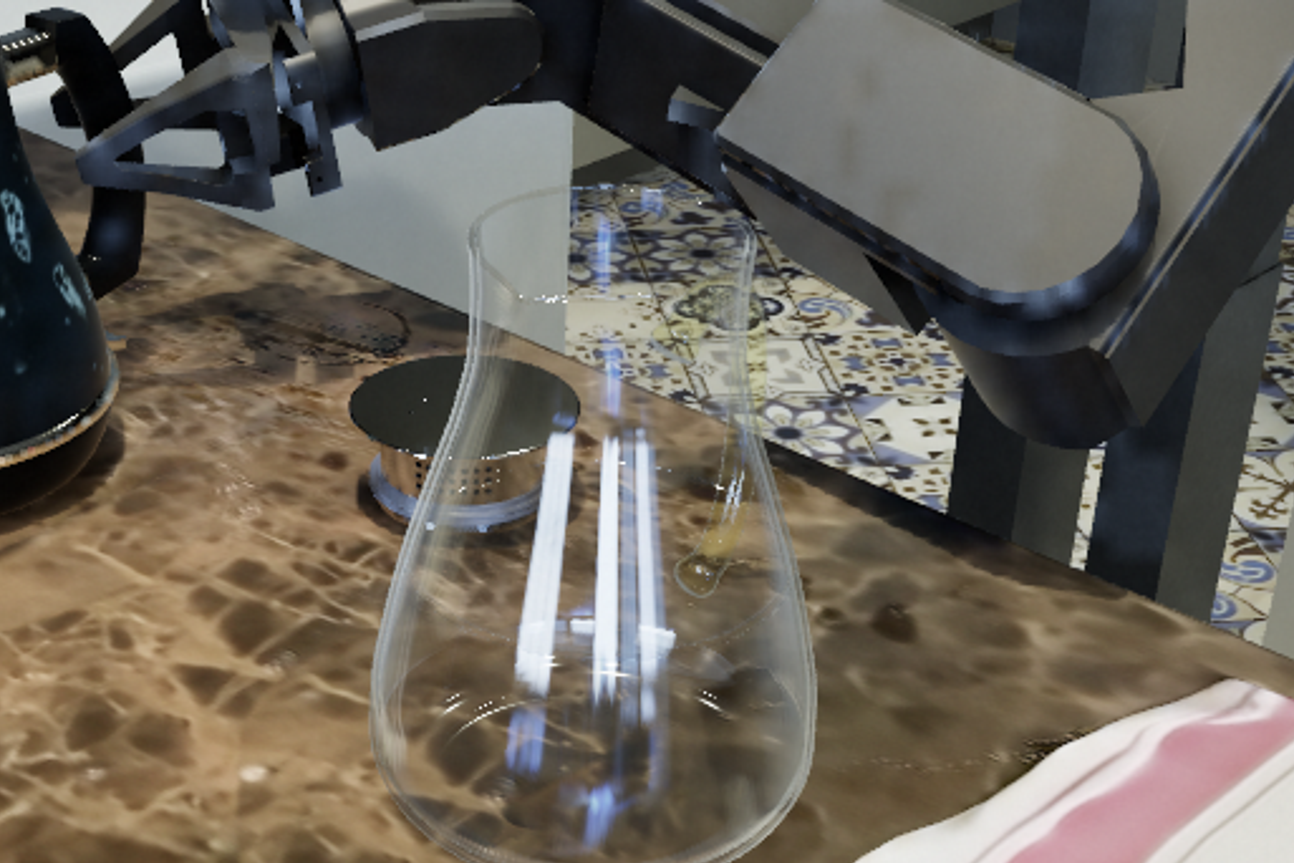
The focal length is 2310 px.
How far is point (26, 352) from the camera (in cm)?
87.7
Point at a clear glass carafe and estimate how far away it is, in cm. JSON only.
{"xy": [649, 647], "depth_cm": 65.7}
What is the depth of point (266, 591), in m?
0.857
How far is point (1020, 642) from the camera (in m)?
0.824
